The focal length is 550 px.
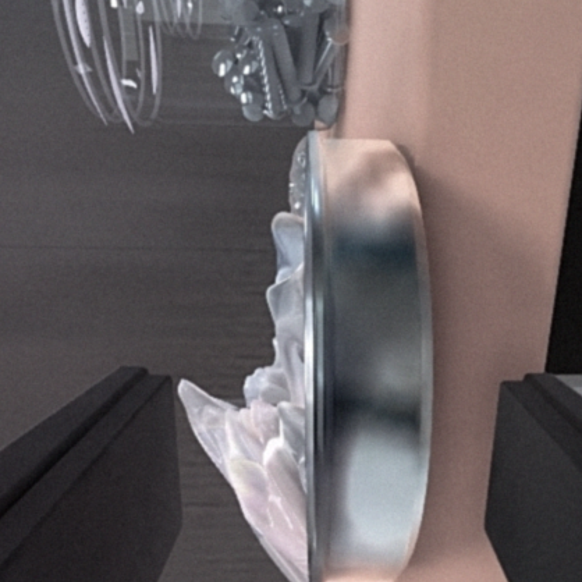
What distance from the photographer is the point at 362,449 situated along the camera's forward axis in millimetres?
67

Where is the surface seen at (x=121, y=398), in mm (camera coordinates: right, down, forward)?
(-18, 12, 62)

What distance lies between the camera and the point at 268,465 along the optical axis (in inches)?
9.41

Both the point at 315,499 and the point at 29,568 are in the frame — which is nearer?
the point at 29,568

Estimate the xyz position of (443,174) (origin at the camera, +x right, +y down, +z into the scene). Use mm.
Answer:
(23, -17, 84)

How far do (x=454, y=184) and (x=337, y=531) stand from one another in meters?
0.054

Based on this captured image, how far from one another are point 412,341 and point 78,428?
0.039m

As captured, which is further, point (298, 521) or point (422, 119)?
point (298, 521)

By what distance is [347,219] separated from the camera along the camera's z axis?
0.074 meters

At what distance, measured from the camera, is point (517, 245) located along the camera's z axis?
86 millimetres

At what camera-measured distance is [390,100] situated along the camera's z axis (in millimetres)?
110

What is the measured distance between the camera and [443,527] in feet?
0.315

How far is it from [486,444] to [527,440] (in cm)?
3.8

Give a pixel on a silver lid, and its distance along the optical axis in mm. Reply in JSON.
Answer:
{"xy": [386, 259], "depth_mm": 71}

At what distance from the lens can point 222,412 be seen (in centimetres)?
31.1

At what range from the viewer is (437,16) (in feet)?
0.265

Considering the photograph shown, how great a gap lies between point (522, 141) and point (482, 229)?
0.045 ft

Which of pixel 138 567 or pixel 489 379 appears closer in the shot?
pixel 138 567
